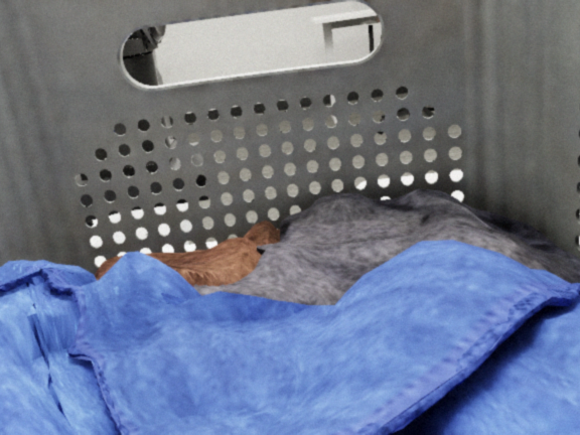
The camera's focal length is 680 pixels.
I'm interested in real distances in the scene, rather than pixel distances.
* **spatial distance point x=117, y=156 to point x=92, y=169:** 0.013 metres.
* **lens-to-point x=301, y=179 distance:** 0.308 metres.
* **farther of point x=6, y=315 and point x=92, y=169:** Point x=92, y=169.
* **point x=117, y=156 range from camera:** 0.302 metres.
